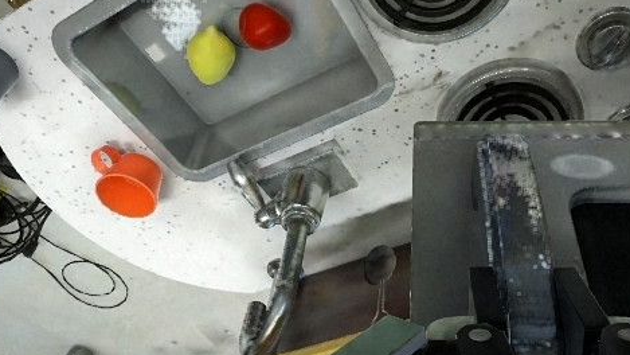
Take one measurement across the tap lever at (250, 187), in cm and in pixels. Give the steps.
True size ≈ 7.5 cm
Opposite edges: (234, 158), (273, 227)
Size in the image = √((273 − 234)² + (227 − 158)²) = 79 px
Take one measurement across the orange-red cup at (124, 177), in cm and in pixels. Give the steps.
True size ≈ 6.2 cm
Opposite edges: (115, 212), (131, 153)
Size in the image = √((131 − 115)² + (212 − 153)²) = 61 px
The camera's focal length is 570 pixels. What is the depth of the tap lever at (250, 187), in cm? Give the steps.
Depth = focal length × true size ÷ size in the image = 570 × 7.5 ÷ 79 = 54.1 cm
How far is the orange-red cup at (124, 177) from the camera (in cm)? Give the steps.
Depth = focal length × true size ÷ size in the image = 570 × 6.2 ÷ 61 = 57.9 cm
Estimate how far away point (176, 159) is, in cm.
57.8
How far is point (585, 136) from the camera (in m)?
0.25
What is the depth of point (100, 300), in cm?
170.3
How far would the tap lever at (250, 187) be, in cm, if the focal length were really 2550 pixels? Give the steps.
Depth = focal length × true size ÷ size in the image = 2550 × 7.5 ÷ 79 = 242.1 cm
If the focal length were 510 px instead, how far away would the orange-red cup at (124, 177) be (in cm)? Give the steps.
Depth = focal length × true size ÷ size in the image = 510 × 6.2 ÷ 61 = 51.8 cm
